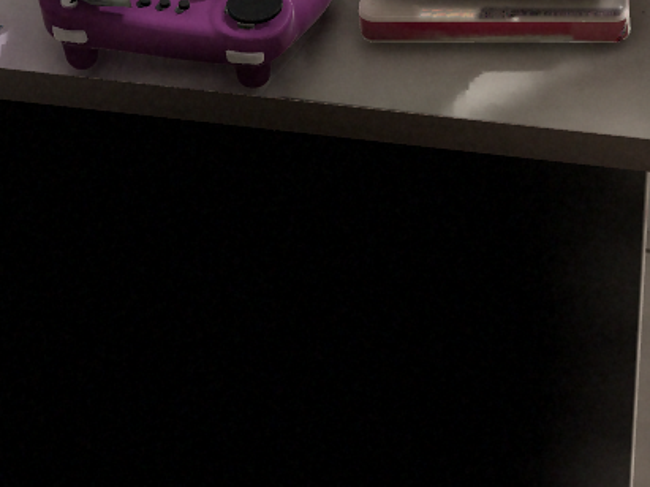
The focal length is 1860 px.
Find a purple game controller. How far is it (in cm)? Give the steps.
Position in the image: (209, 33)
Edges: (41, 10), (316, 21)
Size in pixels = √((316 − 41)² + (21 − 10)²) = 275 px
Actual size ≈ 15.0 cm
Depth = focal length × actual size ÷ size in pixels = 1860 × 15.0 ÷ 275 = 101.5 cm
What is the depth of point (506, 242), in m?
1.09
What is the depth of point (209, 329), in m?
1.20
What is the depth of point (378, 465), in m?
1.27
